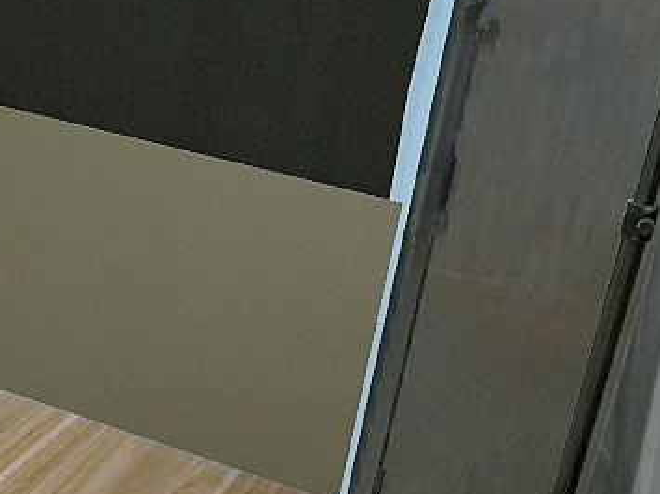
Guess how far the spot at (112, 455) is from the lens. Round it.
1.1m.

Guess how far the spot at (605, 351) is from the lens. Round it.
1.1m.

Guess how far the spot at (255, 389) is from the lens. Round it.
2.4m.

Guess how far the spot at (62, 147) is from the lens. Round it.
2.3m.

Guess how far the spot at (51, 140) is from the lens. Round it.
2.3m.

